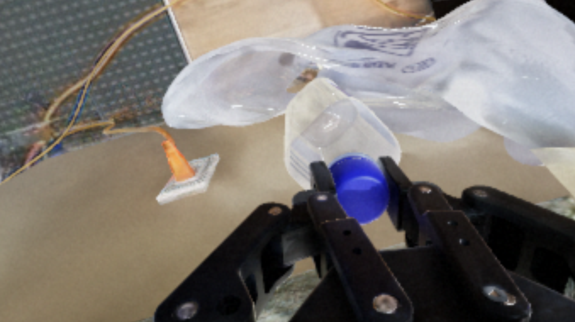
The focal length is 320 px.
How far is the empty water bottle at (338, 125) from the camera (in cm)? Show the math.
True span: about 5.8 cm
Opposite edges: (285, 141), (376, 115)
Span in the image = sqrt((376 - 285)^2 + (141 - 115)^2) = 95 px
Depth = focal length * true span / span in the image = 320 * 5.8 / 95 = 19.5 cm
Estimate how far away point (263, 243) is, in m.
0.104
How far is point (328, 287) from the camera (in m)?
0.085
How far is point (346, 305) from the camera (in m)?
0.078
